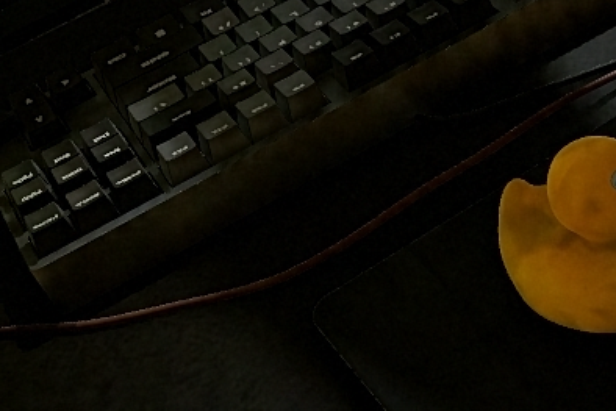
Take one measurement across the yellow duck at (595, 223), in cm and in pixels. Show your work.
True span ~ 6.9 cm
Edge pixels: (580, 139), (615, 332)
Span in pixels = sqrt((615 - 580)**2 + (332 - 139)**2) = 196 px
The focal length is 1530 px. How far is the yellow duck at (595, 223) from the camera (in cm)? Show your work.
Distance from the camera = focal length * true span / span in pixels = 1530 * 6.9 / 196 = 53.9 cm
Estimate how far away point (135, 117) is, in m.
0.674
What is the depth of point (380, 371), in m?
0.560
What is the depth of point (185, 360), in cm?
60.6
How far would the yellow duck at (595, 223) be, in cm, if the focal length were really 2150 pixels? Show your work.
Distance from the camera = focal length * true span / span in pixels = 2150 * 6.9 / 196 = 75.7 cm
